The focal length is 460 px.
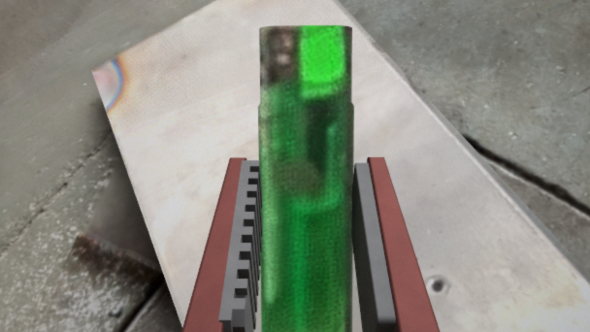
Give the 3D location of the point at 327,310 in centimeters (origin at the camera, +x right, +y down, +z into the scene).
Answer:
(0.8, 3.5, 11.2)

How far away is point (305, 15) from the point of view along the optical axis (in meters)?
0.365

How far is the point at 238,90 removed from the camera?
343 mm

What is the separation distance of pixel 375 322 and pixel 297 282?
0.118 ft

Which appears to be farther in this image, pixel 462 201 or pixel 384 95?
pixel 384 95

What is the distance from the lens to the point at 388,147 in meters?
0.292

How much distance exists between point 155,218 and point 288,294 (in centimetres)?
21.4

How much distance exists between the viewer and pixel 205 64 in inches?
14.34

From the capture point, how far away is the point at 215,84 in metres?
0.351

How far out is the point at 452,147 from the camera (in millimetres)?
282

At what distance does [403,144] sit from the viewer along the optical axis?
290 millimetres

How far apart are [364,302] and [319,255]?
2.2 centimetres

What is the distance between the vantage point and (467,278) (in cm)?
24.3

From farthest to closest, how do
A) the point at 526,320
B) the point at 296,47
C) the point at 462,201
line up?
the point at 462,201 → the point at 526,320 → the point at 296,47

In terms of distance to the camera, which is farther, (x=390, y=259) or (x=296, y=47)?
(x=296, y=47)

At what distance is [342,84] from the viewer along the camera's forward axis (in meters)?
0.106

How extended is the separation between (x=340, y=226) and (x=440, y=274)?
0.159m

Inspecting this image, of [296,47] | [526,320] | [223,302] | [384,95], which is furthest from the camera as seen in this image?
[384,95]

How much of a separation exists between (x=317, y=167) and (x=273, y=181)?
0.011m

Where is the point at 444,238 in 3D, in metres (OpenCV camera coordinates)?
(0.083, 0.040, 0.256)

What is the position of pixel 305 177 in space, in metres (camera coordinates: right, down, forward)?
(0.002, 0.003, 0.108)

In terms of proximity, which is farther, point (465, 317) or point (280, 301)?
point (465, 317)
